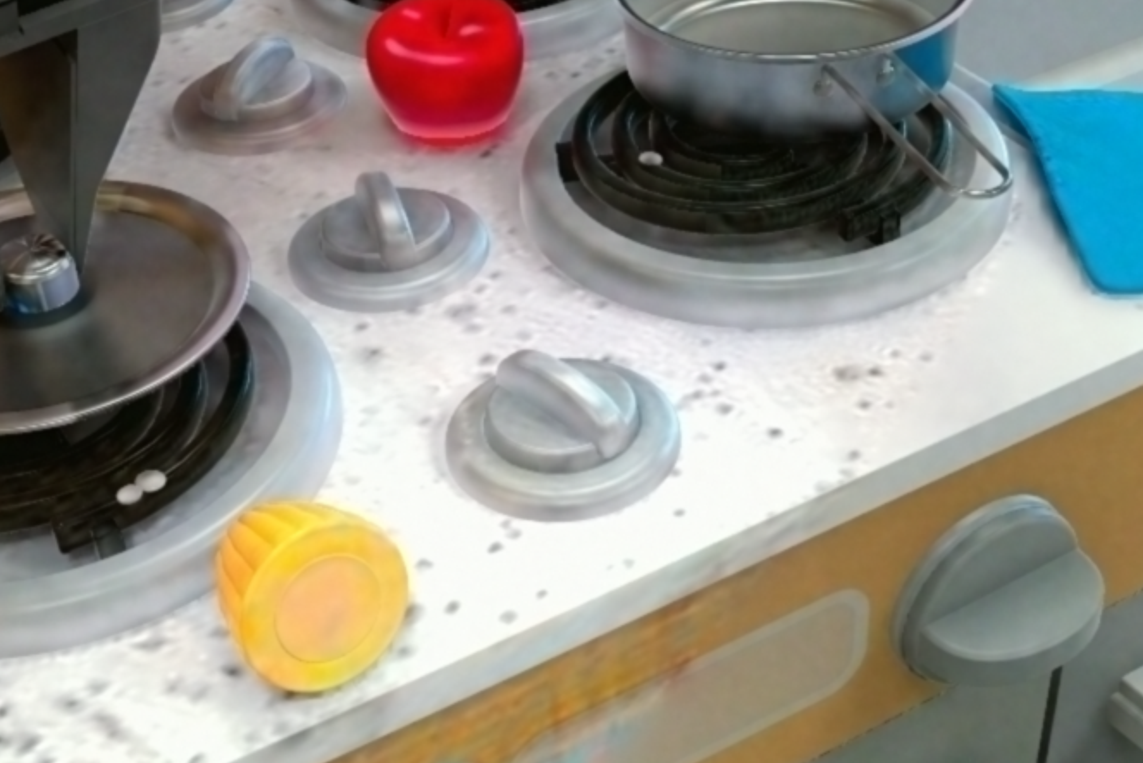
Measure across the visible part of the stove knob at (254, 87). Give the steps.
Actual span ≈ 2.2 cm
Opposite edges: (233, 58), (276, 117)
Span in the image = √((276 - 233)² + (117 - 58)²) = 73 px
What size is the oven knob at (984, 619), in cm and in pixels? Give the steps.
Actual span ≈ 5.2 cm
Opposite edges: (911, 666), (1086, 554)
Span in the image = √((1086 - 911)² + (666 - 554)²) = 208 px
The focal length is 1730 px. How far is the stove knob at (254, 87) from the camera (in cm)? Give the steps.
Distance = focal length · actual span / span in the image = 1730 · 2.2 / 73 = 52.1 cm
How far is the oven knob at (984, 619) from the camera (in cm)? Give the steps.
Distance = focal length · actual span / span in the image = 1730 · 5.2 / 208 = 43.2 cm
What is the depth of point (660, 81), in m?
0.462
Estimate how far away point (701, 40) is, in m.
0.505
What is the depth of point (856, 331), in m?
0.423
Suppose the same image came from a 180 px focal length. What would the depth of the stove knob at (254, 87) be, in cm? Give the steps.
Distance = focal length · actual span / span in the image = 180 · 2.2 / 73 = 5.4 cm
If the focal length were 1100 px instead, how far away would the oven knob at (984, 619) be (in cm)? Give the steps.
Distance = focal length · actual span / span in the image = 1100 · 5.2 / 208 = 27.5 cm
